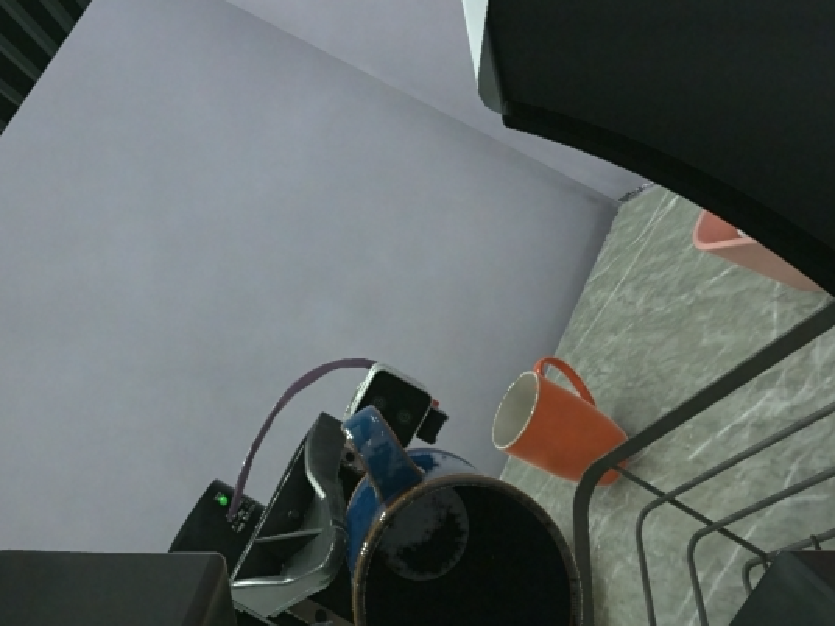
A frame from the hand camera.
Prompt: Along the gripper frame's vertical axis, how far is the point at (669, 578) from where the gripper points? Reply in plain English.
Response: The up/down offset of the point at (669, 578) from the tool axis, in the tool frame, is 19.5 centimetres down.

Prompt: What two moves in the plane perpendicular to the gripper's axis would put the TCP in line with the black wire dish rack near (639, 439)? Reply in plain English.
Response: To center the black wire dish rack near (639, 439) on the tool axis, the gripper moves 15.1 centimetres right and 5.4 centimetres down.

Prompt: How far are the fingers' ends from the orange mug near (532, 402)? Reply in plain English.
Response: Distance from the claw tips to the orange mug near (532, 402) is estimated at 44.0 centimetres.

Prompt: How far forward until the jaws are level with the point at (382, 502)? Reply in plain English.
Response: In the gripper's forward direction, the gap from the tips to the point at (382, 502) measures 3.5 centimetres.

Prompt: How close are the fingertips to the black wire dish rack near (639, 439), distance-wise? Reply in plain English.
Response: Measured at the fingertips, my distance to the black wire dish rack near (639, 439) is 21.7 centimetres.

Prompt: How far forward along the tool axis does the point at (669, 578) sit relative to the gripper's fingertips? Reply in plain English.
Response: Along the tool axis, the point at (669, 578) sits beyond the tool tip by 18.9 centimetres.

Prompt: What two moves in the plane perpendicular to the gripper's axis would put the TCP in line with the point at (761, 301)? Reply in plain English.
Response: To line the gripper up with the point at (761, 301) in its own frame, it should move 31.9 centimetres right and 1.9 centimetres down.

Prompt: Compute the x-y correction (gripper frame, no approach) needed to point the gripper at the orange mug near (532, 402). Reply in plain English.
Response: In the gripper's own frame, pointing the fingers straight at the orange mug near (532, 402) calls for a shift of 17.8 centimetres right and 15.9 centimetres down.

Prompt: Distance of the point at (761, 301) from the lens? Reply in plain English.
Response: Along the camera's viewing axis, the point at (761, 301) is 40.0 centimetres out.

